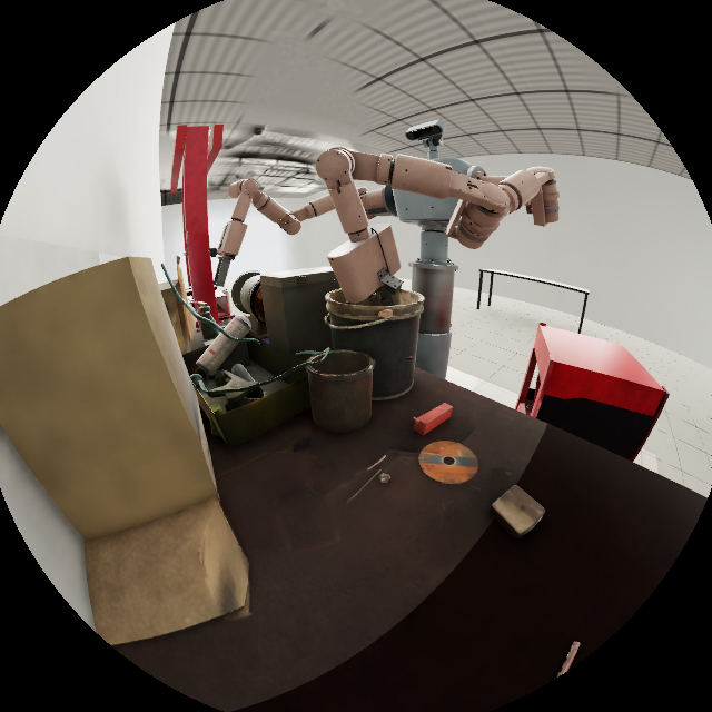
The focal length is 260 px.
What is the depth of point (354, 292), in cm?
44.5
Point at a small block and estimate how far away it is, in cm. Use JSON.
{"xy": [513, 512], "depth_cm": 23.7}
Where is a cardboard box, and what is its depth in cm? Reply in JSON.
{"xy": [135, 466], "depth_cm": 19.3}
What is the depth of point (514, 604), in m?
0.140
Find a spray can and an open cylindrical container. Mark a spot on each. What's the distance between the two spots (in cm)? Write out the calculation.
Spray can: pixel (217, 348), depth: about 56.4 cm
Open cylindrical container: pixel (334, 409), depth: about 40.1 cm
Difference across the image: about 31.3 cm
Depth difference = 56.4 - 40.1 = 16.3 cm
Total distance = sqrt(difference across the image^2 + depth difference^2) = sqrt(31.3^2 + 16.3^2) = 35.3 cm
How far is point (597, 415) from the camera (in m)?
0.492
